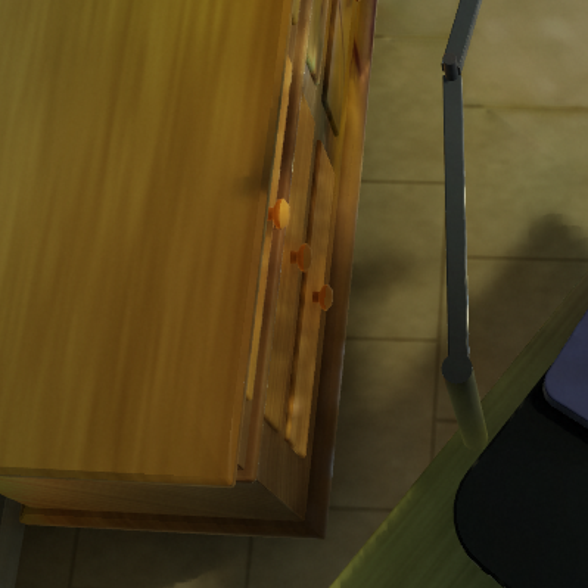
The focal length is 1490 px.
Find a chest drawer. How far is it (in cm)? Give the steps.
Pixel: (313, 285)
Opposite edges: (298, 455), (330, 165)
Span in pixels = sqrt((330 - 298)^2 + (455 - 165)^2) = 292 px
Real span: about 50.0 cm
Depth = focal length * real span / span in pixels = 1490 * 50.0 / 292 = 255.1 cm
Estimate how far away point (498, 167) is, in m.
2.850
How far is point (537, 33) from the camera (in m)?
2.950
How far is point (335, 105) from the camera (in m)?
2.619
